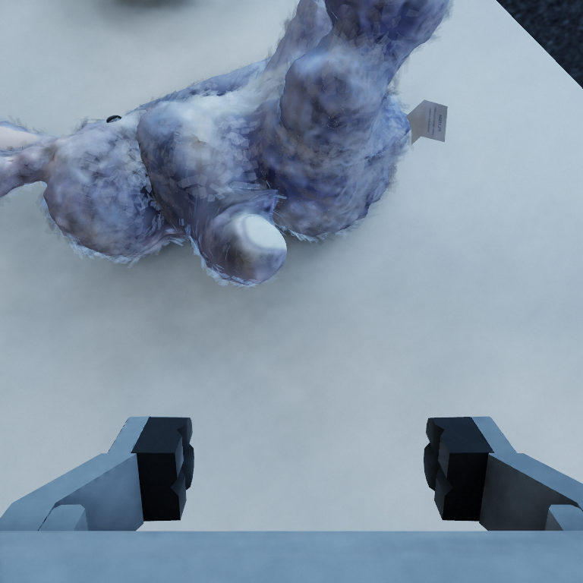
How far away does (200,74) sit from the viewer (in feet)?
1.289

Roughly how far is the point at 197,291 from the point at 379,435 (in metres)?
0.163

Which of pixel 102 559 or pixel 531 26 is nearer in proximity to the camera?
pixel 102 559

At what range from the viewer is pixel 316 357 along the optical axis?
0.343 meters

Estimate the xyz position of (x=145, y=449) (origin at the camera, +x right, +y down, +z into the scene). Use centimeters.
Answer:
(-3.1, 3.4, 10.6)

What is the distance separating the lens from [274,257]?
24.1cm

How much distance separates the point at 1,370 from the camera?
0.374 meters

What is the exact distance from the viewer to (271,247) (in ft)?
0.783

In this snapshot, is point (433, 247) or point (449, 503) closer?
point (449, 503)

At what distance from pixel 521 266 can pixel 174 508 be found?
0.296 meters

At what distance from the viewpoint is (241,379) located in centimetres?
34.8

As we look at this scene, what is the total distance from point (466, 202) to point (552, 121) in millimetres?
84

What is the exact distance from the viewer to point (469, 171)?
0.350 metres

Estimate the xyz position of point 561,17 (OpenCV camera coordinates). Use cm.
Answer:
(62.4, -63.4, 114.0)

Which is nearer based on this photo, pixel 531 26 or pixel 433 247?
pixel 433 247

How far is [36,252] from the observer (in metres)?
0.387

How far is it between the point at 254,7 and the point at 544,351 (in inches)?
13.35
